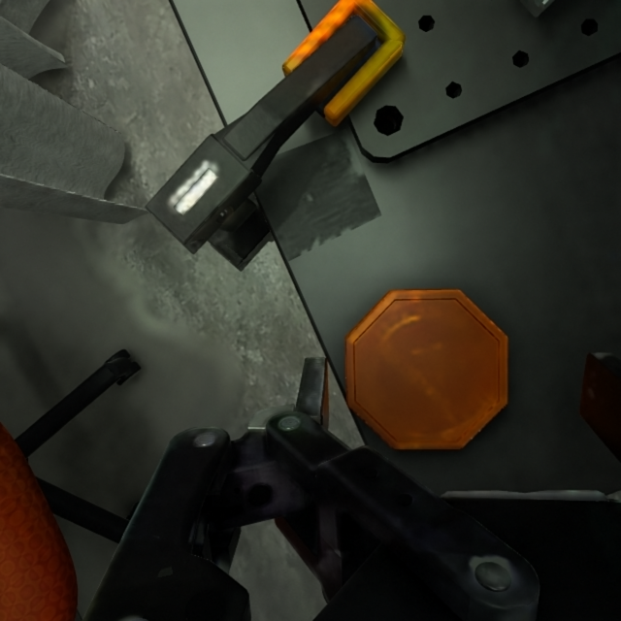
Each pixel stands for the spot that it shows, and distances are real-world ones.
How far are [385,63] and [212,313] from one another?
89.2 cm

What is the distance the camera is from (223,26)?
0.203 m

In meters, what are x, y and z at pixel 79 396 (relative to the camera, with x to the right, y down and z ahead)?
(-0.424, 0.157, 0.952)

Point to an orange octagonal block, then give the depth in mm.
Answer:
[427,355], 204 mm

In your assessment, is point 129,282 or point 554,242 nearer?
point 554,242

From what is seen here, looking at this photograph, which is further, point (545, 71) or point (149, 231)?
point (149, 231)

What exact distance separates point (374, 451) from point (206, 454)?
35mm

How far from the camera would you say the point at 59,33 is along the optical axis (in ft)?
3.278

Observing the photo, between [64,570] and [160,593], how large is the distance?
566mm

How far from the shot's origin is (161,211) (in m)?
0.164

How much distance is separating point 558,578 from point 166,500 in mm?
66

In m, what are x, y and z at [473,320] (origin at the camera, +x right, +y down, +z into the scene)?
(0.063, 0.004, 0.202)

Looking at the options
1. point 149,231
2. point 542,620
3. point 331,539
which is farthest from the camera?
point 149,231

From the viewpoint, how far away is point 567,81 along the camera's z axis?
197 millimetres

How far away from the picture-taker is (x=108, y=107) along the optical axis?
3.305 feet

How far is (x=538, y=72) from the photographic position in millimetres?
185

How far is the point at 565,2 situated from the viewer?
18.3cm

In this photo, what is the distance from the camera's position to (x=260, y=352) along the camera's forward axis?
3.403 ft
